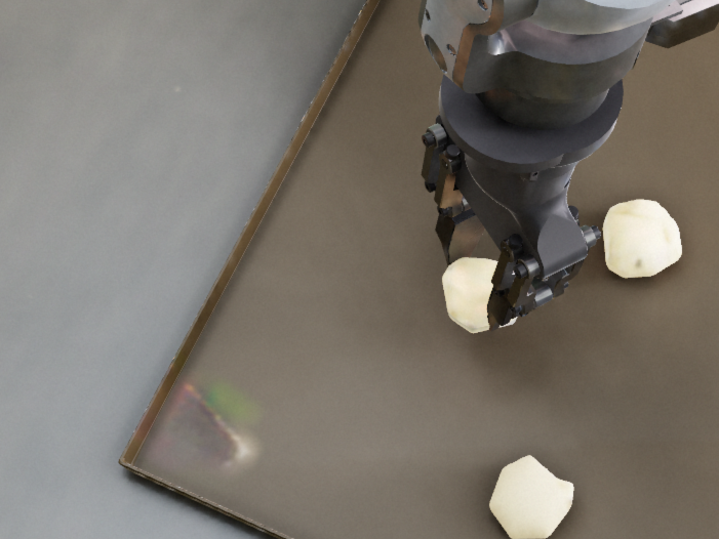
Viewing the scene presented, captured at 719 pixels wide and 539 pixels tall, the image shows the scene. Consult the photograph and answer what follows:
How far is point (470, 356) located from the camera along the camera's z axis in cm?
103.9

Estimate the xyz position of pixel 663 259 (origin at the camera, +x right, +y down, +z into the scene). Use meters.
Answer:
(0.156, -0.005, 1.038)

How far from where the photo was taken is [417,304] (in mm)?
1051

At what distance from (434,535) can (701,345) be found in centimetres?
17.1

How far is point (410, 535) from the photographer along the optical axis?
1005 millimetres

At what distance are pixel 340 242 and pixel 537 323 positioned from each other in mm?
113

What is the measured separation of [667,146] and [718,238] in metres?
0.059

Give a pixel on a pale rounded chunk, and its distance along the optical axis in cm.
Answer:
(631,234), 103.6 cm

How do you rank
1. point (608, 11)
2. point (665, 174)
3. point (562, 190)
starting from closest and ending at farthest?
1. point (608, 11)
2. point (562, 190)
3. point (665, 174)

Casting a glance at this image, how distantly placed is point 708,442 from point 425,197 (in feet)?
0.649

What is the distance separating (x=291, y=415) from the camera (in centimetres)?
103.0

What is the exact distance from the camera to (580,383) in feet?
3.386

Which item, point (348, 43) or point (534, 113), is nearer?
point (534, 113)

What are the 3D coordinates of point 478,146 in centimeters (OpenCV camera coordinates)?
(4.8, -5.0, 82.3)

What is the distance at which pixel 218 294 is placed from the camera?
1.053m

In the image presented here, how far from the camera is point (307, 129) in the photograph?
3.567 feet

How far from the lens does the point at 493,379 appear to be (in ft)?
3.393

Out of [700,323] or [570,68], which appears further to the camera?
[700,323]
